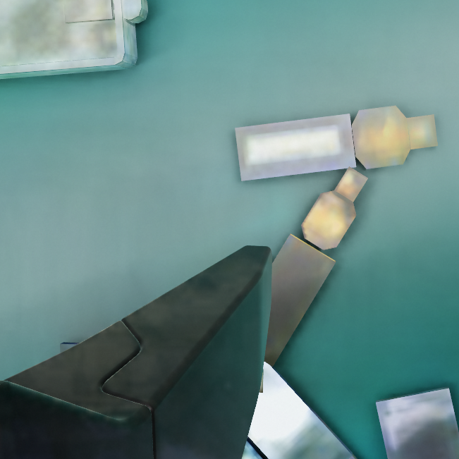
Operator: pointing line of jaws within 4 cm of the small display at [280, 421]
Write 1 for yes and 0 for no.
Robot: 0
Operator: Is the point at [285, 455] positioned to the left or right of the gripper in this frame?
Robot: Left, I think.
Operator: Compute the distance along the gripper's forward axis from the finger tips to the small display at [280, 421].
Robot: Around 3.2 cm forward.
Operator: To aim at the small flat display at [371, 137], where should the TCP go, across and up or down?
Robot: About 0.0 cm to the left and 0.9 cm up.
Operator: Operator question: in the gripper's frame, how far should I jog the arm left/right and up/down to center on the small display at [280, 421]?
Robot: To line the gripper up with the small display at [280, 421] in its own frame, it should move 1.9 cm to the left and 5.1 cm down.
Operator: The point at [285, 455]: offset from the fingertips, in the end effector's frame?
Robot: The hand-frame displacement from the fingertips to the point at [285, 455] is 1.8 cm to the left, 5.9 cm down and 3.0 cm forward.
